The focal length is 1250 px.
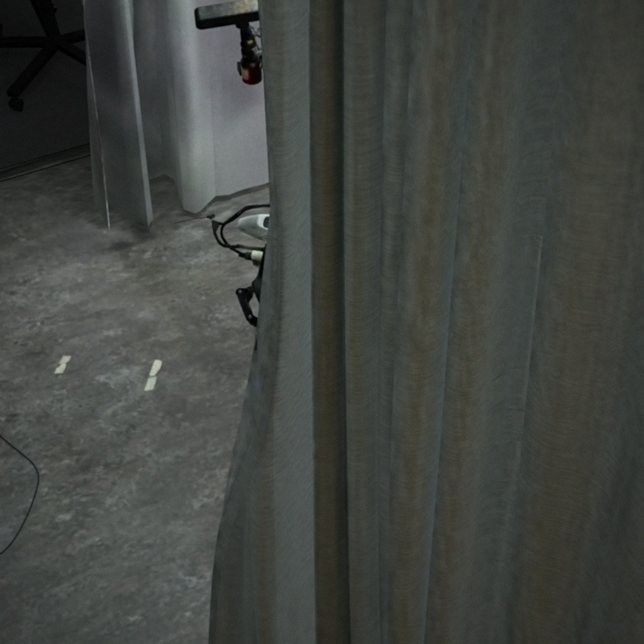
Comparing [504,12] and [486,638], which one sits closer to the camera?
[504,12]

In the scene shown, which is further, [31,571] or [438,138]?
[31,571]

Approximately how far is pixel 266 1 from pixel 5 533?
214.5 cm

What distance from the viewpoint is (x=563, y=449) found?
5.004ft

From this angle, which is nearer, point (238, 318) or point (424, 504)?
point (424, 504)

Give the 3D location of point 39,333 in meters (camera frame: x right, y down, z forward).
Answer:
(-0.857, 0.033, 3.792)

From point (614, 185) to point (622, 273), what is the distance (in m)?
0.11

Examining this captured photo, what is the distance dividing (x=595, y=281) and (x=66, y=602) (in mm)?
2175

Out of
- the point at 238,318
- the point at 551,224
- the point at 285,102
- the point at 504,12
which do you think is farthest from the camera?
the point at 238,318

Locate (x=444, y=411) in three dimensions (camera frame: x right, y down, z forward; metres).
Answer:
(0.161, 0.117, 1.633)

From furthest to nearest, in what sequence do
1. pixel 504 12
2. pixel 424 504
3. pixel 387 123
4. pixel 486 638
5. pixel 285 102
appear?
1. pixel 486 638
2. pixel 424 504
3. pixel 285 102
4. pixel 387 123
5. pixel 504 12

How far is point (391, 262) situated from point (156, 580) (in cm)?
187.1

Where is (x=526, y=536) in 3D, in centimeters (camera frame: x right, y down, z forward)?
(27.6, 28.9, 168.4)

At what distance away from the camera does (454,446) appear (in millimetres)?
1665

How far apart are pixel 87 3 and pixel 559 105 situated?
2.63 metres

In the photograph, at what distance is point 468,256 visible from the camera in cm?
142.1

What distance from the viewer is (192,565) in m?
3.23

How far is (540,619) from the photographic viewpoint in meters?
1.80

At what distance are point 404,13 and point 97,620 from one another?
7.203 feet

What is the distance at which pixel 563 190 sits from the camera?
1.25 m

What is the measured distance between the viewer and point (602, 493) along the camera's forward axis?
1.53m

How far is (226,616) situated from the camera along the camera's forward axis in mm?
2500

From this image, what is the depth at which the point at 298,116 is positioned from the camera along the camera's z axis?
5.359 feet
